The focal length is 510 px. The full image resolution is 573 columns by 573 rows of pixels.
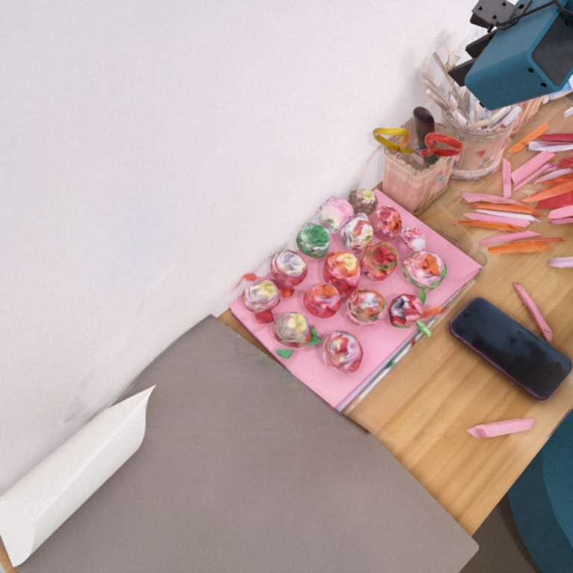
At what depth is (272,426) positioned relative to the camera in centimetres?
62.8

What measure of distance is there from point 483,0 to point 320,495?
0.544 meters

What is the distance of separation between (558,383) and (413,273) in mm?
225

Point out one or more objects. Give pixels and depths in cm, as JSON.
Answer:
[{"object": "dark phone", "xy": [478, 323], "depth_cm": 68.6}, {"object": "red flat scrap", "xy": [553, 204], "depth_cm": 79.0}, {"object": "curled white sheet", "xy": [112, 431], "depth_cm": 57.0}, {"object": "orange strip", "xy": [515, 246], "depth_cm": 75.4}]

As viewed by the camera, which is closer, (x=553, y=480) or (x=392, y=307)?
(x=392, y=307)

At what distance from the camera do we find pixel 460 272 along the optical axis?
2.388ft

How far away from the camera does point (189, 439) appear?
62.6 centimetres

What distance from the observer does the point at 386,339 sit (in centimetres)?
68.2

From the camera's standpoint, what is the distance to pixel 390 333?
686 mm

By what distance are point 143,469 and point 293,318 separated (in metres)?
0.258

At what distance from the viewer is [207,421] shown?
25.04 inches

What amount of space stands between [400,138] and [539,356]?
1.226 ft

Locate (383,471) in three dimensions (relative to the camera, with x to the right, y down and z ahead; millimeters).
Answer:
(114, 216, 594)

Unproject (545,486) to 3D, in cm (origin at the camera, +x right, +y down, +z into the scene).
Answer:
(51.1, 39.4, 100.4)

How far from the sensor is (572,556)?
0.959 metres

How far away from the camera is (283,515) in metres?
0.576

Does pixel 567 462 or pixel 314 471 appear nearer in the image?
pixel 314 471

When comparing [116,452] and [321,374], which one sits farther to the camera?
[321,374]
